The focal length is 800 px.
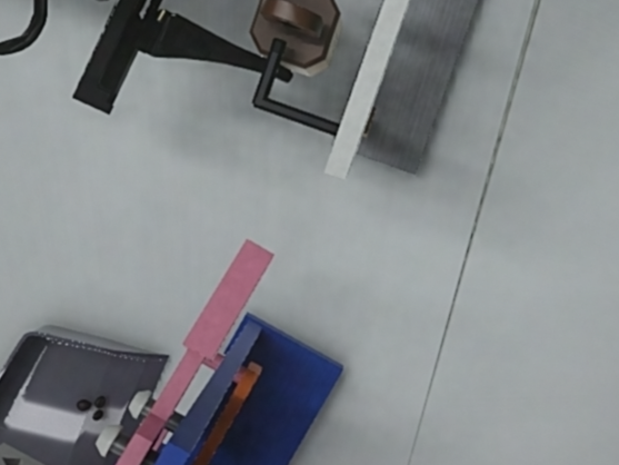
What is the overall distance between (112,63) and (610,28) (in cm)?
31.5

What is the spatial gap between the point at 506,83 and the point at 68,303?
0.325 m

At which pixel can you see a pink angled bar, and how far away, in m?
[152,432], 0.326 m

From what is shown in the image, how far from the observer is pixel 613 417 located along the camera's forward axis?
53.2 centimetres

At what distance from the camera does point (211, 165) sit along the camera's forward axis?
53.3 centimetres

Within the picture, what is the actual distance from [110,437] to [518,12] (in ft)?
1.180

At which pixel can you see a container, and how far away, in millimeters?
(300, 8), 362 millimeters

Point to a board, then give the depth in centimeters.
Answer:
(428, 7), 50.4 centimeters

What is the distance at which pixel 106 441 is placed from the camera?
0.327 metres

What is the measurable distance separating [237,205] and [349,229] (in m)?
0.076

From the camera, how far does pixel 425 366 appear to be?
53.7 centimetres

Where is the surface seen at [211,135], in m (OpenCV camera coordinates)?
(-0.064, -0.064, 0.531)

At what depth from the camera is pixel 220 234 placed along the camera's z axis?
538 mm

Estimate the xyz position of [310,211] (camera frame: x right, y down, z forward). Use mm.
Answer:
(1, -14, 532)

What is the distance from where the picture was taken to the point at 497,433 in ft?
1.767

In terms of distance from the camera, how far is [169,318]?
546mm

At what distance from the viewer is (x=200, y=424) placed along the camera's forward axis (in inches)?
13.55
